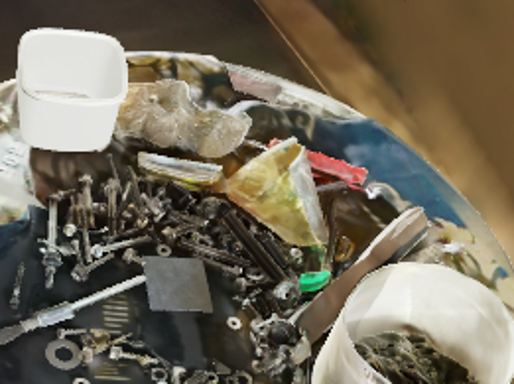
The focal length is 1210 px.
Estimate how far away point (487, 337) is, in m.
1.038
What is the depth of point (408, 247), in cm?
116.2
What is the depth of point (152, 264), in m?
1.059
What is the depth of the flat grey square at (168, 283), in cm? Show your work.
Real size ≈ 5.4 cm
Opposite edges: (146, 283), (206, 283)
Apparent size = 206 - 146 = 60 px
Distance = focal length * real size / apparent size = 1210 * 5.4 / 60 = 108.9 cm
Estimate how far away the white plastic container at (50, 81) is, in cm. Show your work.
Real size ≈ 11.6 cm
Opposite edges: (71, 29), (71, 151)
Apparent size = 151 - 29 = 122 px
Distance = focal length * real size / apparent size = 1210 * 11.6 / 122 = 115.0 cm
